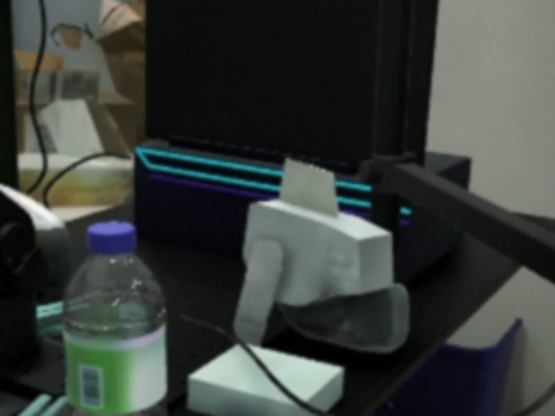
What's farther from the viewpoint: pixel (1, 29) or the boxy white-grey gadget near (350, 295)?
=> pixel (1, 29)
Could you tell me how far apart the boxy white-grey gadget near (350, 295) and pixel (1, 29) really are?
=> 22.2 in
Can you tell how far pixel (200, 209) is from the camera?
=> 45.6 in
Distance of pixel (367, 191) from the lens?
=> 40.7 in
Can you tell how far pixel (371, 388) is from the camera?
=> 31.5 in
Range to pixel (98, 354)?
=> 22.7 in
Quick one: depth of pixel (456, 408)?
=> 73.5 in
